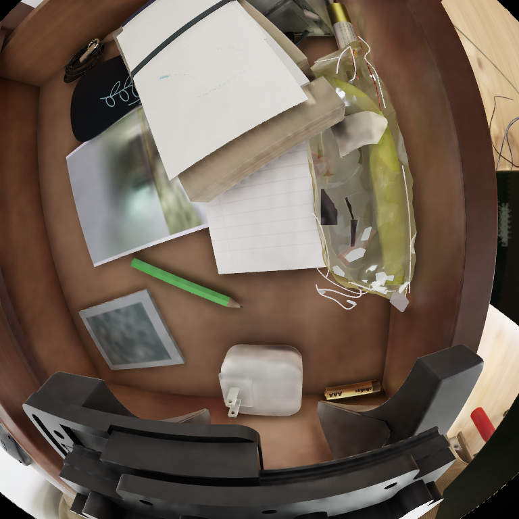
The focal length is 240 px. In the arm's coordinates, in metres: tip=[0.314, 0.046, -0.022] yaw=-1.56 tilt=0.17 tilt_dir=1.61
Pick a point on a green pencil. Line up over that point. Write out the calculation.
Green pencil: pixel (162, 276)
Going straight down, the gripper lands at: (267, 391)
Offset right in the image ≈ -0.072 m
Offset up in the image ≈ 0.083 m
Image right, in the arm's axes = (cos(yaw), sin(yaw)) = (cos(-1.56), sin(-1.56)) = (0.011, -1.000)
Image up, in the arm's axes = (-sin(yaw), cos(yaw)) = (1.000, 0.011)
Move = offset right * image right + offset up * image up = -0.072 * (0.011, -1.000) + 0.083 * (1.000, 0.011) = (0.082, 0.073) m
Goal = tip + move = (0.314, 0.046) + (0.082, 0.073) = (0.396, 0.119) m
Distance to move = sqrt(0.082^2 + 0.073^2) = 0.110 m
Already lined up (within 0.02 m)? 0.110 >= 0.02, so no
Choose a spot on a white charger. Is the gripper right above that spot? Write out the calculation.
White charger: pixel (241, 379)
Going straight down, the gripper lands at: (267, 391)
Offset right in the image ≈ -0.017 m
Offset up in the image ≈ 0.013 m
Image right, in the arm's axes = (cos(yaw), sin(yaw)) = (cos(-1.56), sin(-1.56)) = (0.011, -1.000)
Image up, in the arm's axes = (-sin(yaw), cos(yaw)) = (1.000, 0.011)
Move = offset right * image right + offset up * image up = -0.017 * (0.011, -1.000) + 0.013 * (1.000, 0.011) = (0.013, 0.017) m
Goal = tip + move = (0.314, 0.046) + (0.013, 0.017) = (0.327, 0.063) m
Distance to move = sqrt(0.013^2 + 0.017^2) = 0.021 m
Lined up (within 0.02 m)? 0.021 >= 0.02, so no
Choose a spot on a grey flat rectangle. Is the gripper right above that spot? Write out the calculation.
Grey flat rectangle: pixel (142, 344)
Going straight down, the gripper lands at: (267, 391)
Offset right in the image ≈ -0.111 m
Offset up in the image ≈ 0.019 m
Image right, in the arm's axes = (cos(yaw), sin(yaw)) = (cos(-1.56), sin(-1.56)) = (0.011, -1.000)
Image up, in the arm's axes = (-sin(yaw), cos(yaw)) = (1.000, 0.011)
Move = offset right * image right + offset up * image up = -0.111 * (0.011, -1.000) + 0.019 * (1.000, 0.011) = (0.018, 0.111) m
Goal = tip + move = (0.314, 0.046) + (0.018, 0.111) = (0.332, 0.157) m
Distance to move = sqrt(0.018^2 + 0.111^2) = 0.112 m
Lined up (within 0.02 m)? 0.112 >= 0.02, so no
